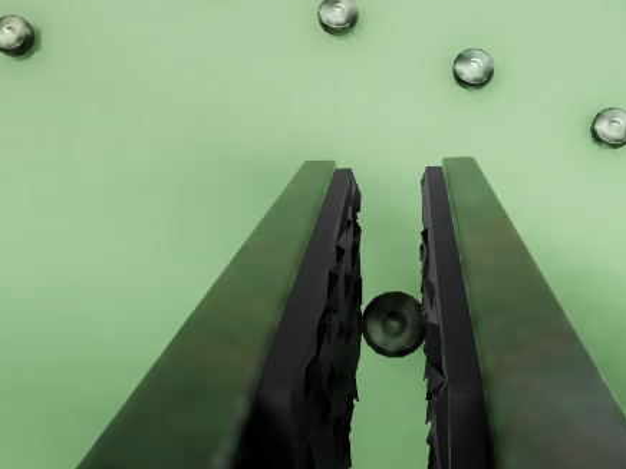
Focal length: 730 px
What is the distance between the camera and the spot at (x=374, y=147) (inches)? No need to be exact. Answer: Depth: 6 in.
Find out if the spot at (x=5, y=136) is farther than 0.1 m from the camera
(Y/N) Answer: Y
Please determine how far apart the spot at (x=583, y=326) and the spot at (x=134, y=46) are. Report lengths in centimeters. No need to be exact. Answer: I'd say 11 cm.
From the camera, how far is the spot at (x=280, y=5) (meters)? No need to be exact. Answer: Roughly 0.16 m.
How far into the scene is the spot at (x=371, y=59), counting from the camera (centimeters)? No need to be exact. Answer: 16 cm.
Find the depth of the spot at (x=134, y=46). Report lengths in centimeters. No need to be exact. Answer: It's about 16 cm away.
